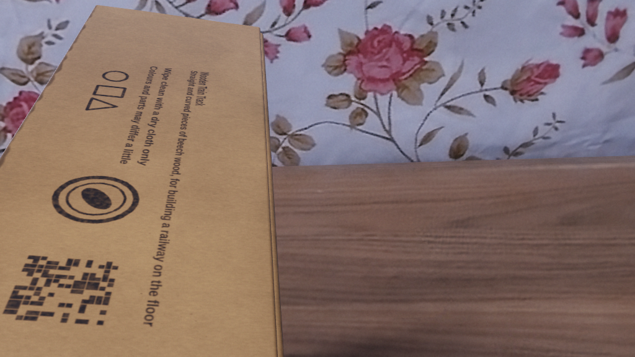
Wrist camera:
the spot at pixel (85,264) compared to the spot at pixel (22,67), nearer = spot at pixel (85,264)
estimated depth of the spot at pixel (306,297) (inches) = 16.6
the spot at pixel (524,287) range from camera (inches) = 16.6
camera-to-spot at pixel (477,160) distance (inches) = 21.8
the spot at pixel (582,262) depth from viewpoint (inches) = 17.4
depth at the spot at pixel (631,319) (inches) = 15.6
3D distance between the spot at pixel (524,287) and the spot at pixel (582,262) (inches) = 2.0
